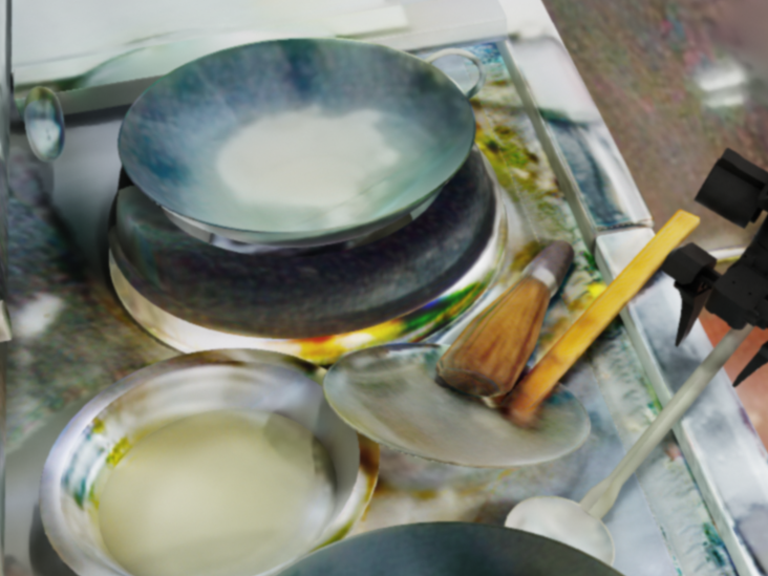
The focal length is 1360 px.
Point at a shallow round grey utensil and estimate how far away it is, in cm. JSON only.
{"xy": [395, 377], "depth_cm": 154.7}
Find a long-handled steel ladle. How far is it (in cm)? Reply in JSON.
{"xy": [575, 520], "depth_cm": 145.3}
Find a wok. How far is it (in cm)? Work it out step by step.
Location: (234, 171)
Edges: (120, 127), (468, 154)
Apparent size = √((468 − 120)² + (154 − 127)²) = 349 px
Actual size ≈ 44.0 cm
Distance = focal length × actual size ÷ apparent size = 1360 × 44.0 ÷ 349 = 171.5 cm
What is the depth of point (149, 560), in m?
1.415
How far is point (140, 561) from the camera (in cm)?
141.5
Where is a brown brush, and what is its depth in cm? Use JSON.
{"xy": [506, 333], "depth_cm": 157.2}
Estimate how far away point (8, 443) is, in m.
1.558
